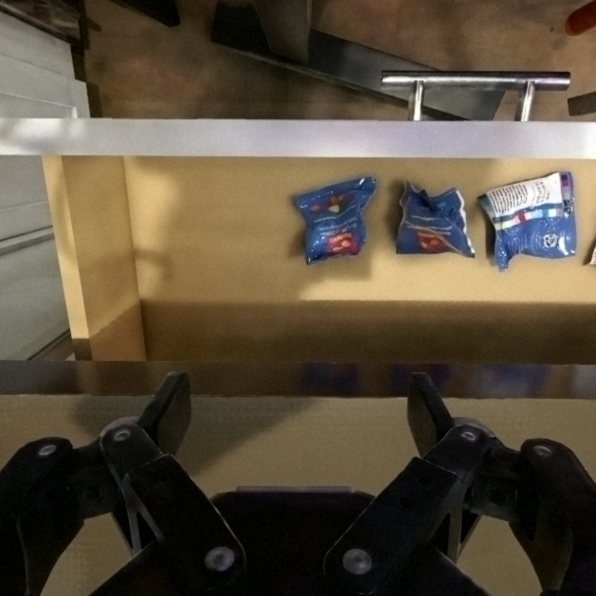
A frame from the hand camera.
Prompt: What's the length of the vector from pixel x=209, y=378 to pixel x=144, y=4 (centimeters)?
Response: 92.8 cm.

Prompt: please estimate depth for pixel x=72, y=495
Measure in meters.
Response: 0.120 m.

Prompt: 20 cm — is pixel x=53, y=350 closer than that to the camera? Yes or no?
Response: No.

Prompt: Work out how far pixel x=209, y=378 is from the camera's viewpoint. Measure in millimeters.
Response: 244 mm.

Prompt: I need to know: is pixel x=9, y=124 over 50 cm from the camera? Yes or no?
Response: No.

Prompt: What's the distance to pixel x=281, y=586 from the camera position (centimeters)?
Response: 8.3 cm.

